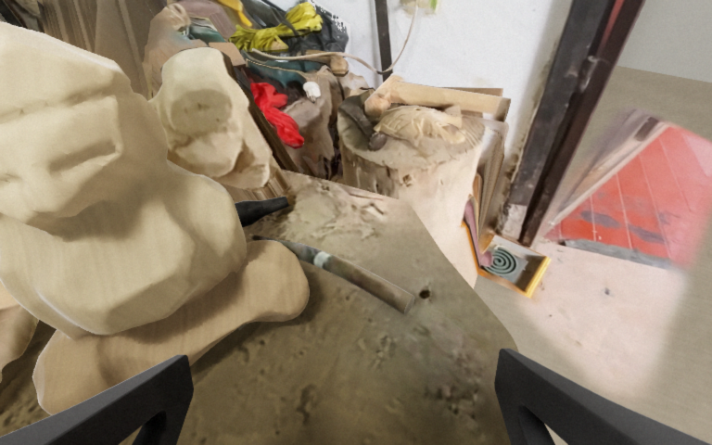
Input: Where along the depth axis is the small yellow-edged box @ [528, 263], counting from the camera? Answer in centimeters.
Output: 105.4 cm
Input: in the picture how much farther away the carving knife @ [347, 269] is than point [84, 234]
Answer in centimeters.
Output: 11.6 cm
Input: Identify the one closer to the camera: point [265, 148] or point [19, 194].
Output: point [19, 194]
Input: Please tell me the depth of point [140, 148] as seen from the camera. Answer in centimeters.
Output: 14.9 cm
Input: ok so point [110, 181] and point [218, 289], which one is further away from the camera in this shot
Output: point [218, 289]
Input: Camera-to-point [155, 42] range? Answer in centimeters.
Output: 63.0 cm
Input: Say how far point [155, 42] is from point [110, 181]. Answer in centimeters.
Output: 63.3 cm
